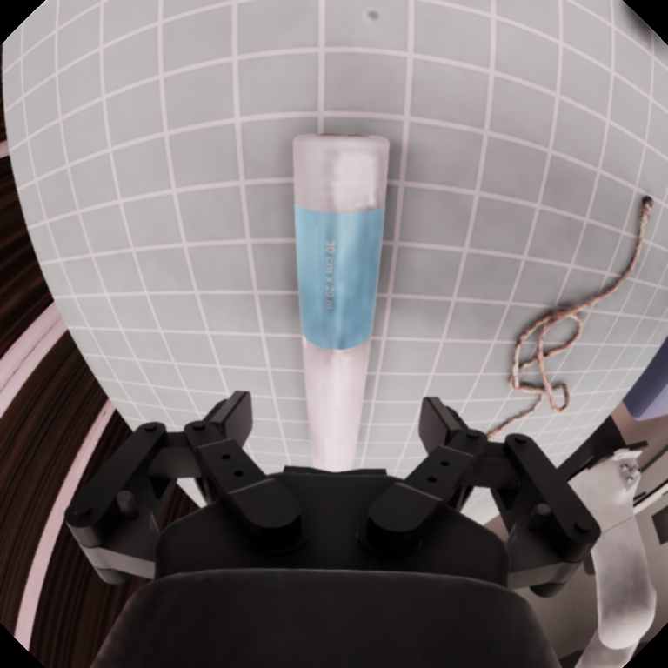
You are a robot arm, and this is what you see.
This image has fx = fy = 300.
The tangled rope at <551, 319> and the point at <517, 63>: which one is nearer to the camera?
The point at <517, 63>.
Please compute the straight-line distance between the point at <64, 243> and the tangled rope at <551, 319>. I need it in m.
0.408 metres.
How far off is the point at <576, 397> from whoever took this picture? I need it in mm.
279 millimetres.
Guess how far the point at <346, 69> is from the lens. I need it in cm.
11.7 centimetres.
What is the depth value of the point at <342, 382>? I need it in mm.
196 millimetres.
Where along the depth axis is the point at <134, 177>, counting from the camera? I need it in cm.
15.2 centimetres.
